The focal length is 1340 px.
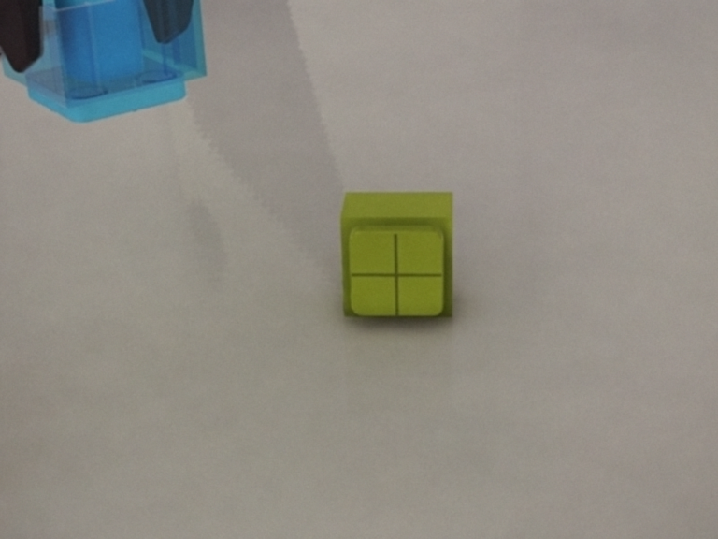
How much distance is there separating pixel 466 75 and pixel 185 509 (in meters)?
0.346

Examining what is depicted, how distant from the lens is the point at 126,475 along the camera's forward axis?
32.0cm

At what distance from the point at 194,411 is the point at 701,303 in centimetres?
15.3

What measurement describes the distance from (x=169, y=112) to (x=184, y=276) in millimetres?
167

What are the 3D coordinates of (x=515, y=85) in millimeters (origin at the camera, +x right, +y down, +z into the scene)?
(69, -81, 592)

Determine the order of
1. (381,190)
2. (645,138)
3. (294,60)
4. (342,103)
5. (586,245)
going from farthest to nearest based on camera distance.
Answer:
1. (294,60)
2. (342,103)
3. (645,138)
4. (381,190)
5. (586,245)

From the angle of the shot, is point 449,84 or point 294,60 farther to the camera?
point 294,60

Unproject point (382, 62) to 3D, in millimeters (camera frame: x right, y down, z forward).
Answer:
(11, -98, 631)

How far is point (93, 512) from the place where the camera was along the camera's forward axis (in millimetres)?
307

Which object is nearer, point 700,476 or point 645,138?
point 700,476

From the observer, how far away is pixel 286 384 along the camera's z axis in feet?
1.173

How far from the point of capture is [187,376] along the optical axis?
0.363 metres

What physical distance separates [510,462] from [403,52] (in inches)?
14.09

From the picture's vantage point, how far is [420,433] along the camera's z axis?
1.093ft

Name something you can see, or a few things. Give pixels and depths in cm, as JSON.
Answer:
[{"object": "lime green toy brick", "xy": [394, 273], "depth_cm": 37.9}]

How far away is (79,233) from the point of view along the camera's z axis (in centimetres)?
45.5

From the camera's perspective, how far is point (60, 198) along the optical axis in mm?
484

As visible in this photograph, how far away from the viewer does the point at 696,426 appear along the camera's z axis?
333 mm
